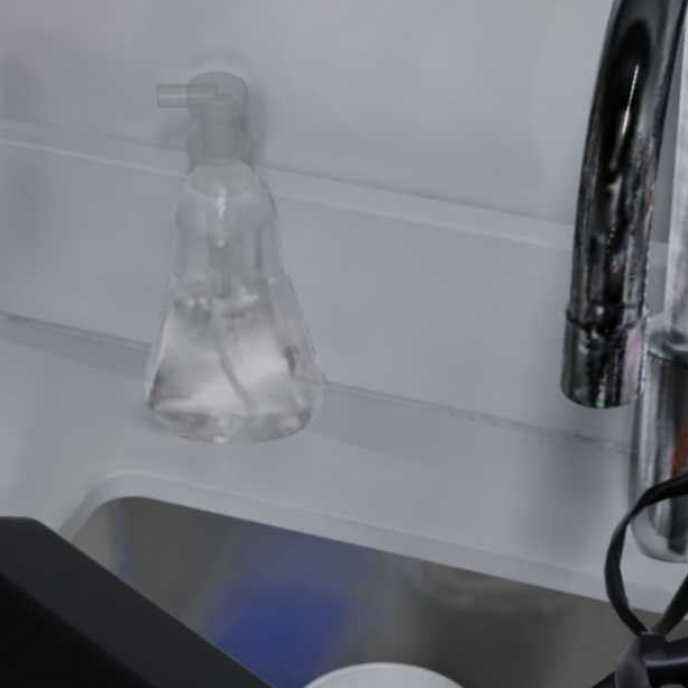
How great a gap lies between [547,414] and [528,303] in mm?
60

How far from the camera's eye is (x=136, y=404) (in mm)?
1588

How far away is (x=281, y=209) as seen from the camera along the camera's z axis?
5.111 ft

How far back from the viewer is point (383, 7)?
4.938 ft

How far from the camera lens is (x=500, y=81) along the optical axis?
1502 mm

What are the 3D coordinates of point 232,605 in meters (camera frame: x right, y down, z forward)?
(-0.053, 0.124, 1.566)

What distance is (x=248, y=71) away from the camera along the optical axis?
1550mm

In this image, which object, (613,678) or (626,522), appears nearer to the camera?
(613,678)

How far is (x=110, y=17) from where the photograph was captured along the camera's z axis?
5.130 feet

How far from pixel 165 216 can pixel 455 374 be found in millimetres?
159

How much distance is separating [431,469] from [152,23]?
0.248m

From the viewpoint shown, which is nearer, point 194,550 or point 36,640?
point 36,640

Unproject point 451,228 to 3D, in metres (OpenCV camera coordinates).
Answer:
(0.050, -0.053, 1.527)

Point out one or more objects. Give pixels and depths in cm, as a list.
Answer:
- clear bottle [223,232]: 151.7 cm

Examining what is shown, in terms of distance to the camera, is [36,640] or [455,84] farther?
[455,84]

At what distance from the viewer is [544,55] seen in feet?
4.877

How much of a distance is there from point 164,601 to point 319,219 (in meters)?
0.198

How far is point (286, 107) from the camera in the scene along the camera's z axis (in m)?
1.552
